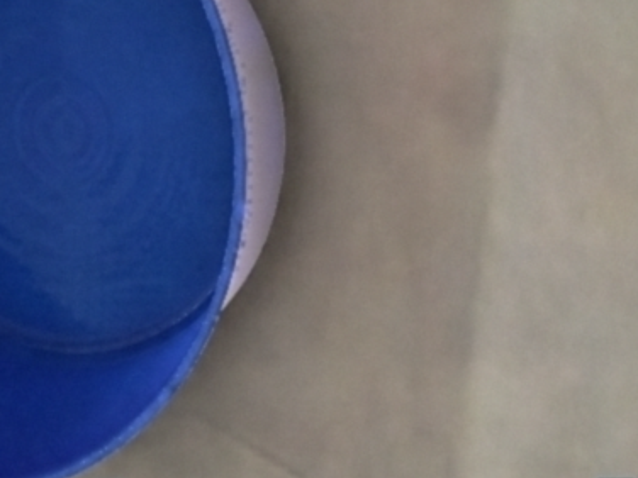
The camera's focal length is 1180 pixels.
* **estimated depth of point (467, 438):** 8.6 in
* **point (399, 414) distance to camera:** 8.7 in
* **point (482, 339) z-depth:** 8.4 in
